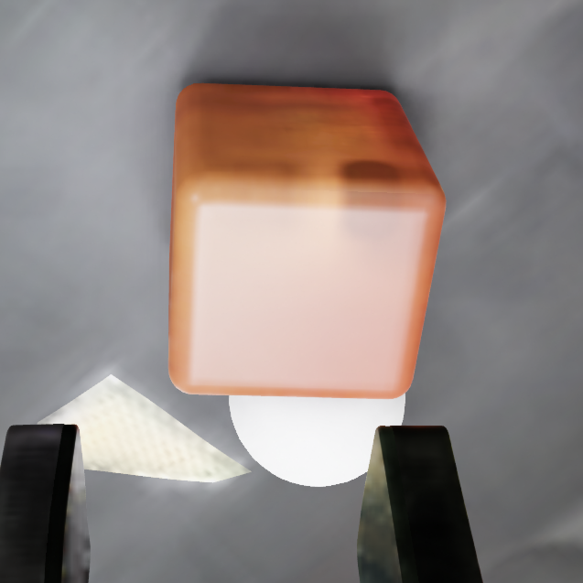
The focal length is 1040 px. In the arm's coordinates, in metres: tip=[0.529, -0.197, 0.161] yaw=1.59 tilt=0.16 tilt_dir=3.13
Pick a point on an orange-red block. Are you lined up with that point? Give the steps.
Orange-red block: at (350, 180)
Where the gripper would land: (213, 45)
Offset right in the image ≈ 0.023 m
Offset up in the image ≈ -0.006 m
Image right, in the arm's axes = (cos(yaw), sin(yaw)) = (cos(1.59), sin(1.59)) = (-0.019, 1.000)
Image up, in the arm's axes = (-sin(yaw), cos(yaw)) = (-1.000, -0.019)
Move = offset right × image right + offset up × image up = 0.023 × (-0.019, 1.000) + (-0.006) × (-1.000, -0.019) = (0.006, 0.023) m
Target = tip + move = (0.529, -0.197) + (0.006, 0.023) = (0.535, -0.174) m
Length of the move = √(0.006² + 0.023²) = 0.024 m
Lined up (within 0.02 m)? 0.024 ≥ 0.02, so no
